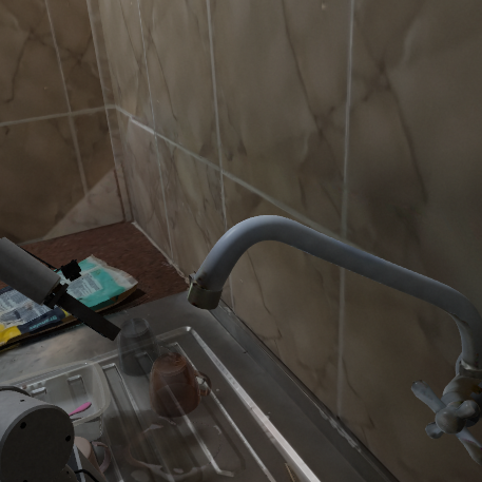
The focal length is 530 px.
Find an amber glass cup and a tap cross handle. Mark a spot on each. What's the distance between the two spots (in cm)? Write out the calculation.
Amber glass cup: at (179, 400), depth ≈ 86.9 cm
Tap cross handle: at (480, 457), depth ≈ 42.0 cm
Offset across the image ≈ 29.5 cm
Depth offset = 86.9 - 42.0 = 44.9 cm
Total distance = sqrt(offset across the image^2 + depth offset^2) = sqrt(29.5^2 + 44.9^2) = 53.7 cm
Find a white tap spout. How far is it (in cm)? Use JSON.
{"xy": [409, 281], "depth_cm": 42.1}
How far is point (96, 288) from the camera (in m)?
1.179
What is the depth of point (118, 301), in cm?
118.5
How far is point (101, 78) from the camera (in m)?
1.435
